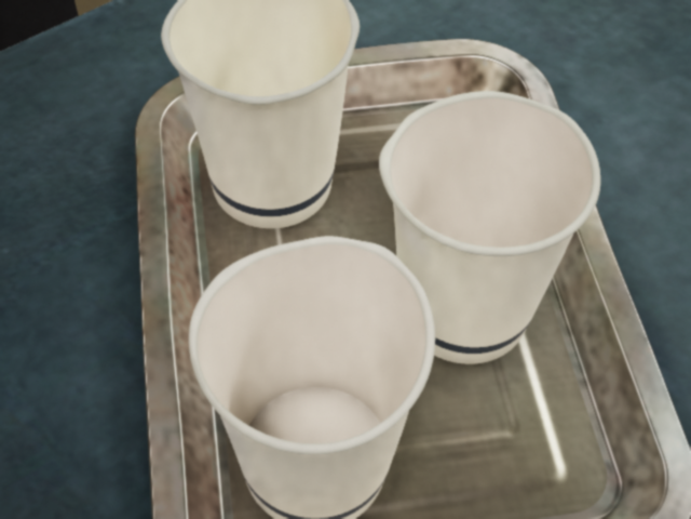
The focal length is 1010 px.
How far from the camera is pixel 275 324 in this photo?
1.145 feet

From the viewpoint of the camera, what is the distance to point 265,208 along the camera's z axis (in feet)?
1.382

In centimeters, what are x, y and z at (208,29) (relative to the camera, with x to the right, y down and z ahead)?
(-5.5, -9.3, 40.8)

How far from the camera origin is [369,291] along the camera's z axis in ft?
1.098

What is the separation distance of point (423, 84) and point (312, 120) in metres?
0.113

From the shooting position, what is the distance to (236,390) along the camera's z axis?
1.154ft

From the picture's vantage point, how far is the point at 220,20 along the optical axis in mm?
410

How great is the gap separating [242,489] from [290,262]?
9.3cm

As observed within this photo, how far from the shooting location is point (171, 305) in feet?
1.292

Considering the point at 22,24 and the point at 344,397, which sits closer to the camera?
the point at 344,397

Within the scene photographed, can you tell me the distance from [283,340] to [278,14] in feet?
0.468

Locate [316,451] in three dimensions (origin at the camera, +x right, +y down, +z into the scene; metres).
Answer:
(-0.008, 0.054, 0.281)

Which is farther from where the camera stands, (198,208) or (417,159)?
(198,208)

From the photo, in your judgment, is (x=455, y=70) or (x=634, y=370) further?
(x=455, y=70)

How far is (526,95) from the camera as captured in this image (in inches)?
18.30

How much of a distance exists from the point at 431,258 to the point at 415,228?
13mm

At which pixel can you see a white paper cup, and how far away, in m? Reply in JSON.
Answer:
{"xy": [499, 188], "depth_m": 0.397}

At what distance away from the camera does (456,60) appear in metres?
0.477
